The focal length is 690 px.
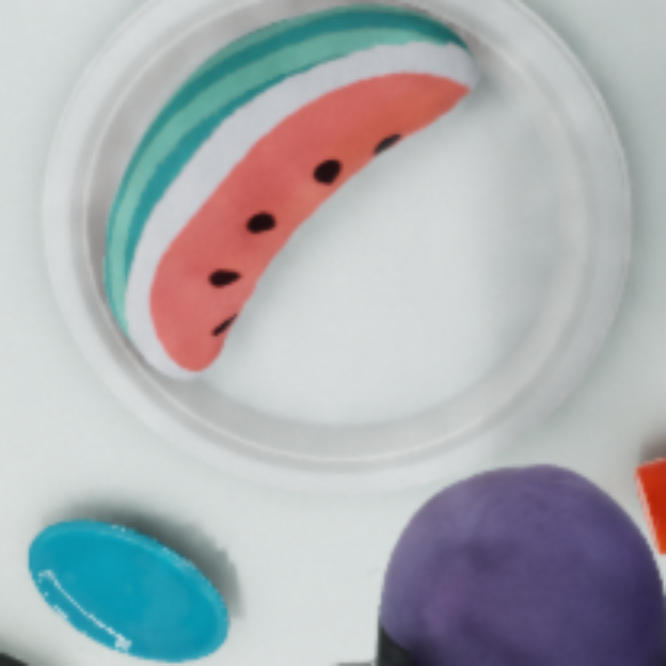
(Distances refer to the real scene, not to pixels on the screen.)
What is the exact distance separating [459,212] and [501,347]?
4.8cm

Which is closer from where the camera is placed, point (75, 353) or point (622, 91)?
point (622, 91)

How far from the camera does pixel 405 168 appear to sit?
7.94 inches

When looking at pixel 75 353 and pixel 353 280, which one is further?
pixel 75 353

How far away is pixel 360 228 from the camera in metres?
0.212

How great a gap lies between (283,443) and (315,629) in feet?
0.386

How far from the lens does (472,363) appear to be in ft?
0.747

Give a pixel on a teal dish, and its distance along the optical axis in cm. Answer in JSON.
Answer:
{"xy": [148, 603], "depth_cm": 29.5}

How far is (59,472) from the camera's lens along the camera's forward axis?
0.271 metres

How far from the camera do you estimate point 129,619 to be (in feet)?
0.998

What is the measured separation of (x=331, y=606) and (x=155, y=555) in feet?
0.272

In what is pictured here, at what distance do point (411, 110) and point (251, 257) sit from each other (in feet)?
0.189

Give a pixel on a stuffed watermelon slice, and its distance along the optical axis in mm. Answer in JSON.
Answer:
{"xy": [232, 155], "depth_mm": 161}

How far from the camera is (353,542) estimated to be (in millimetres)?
272

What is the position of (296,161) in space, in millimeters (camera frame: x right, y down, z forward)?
(-9, -42, 165)

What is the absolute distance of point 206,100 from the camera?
0.526ft

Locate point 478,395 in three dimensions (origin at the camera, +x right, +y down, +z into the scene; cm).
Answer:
(4.8, 2.0, 22.5)

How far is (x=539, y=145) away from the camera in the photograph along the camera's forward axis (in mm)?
191
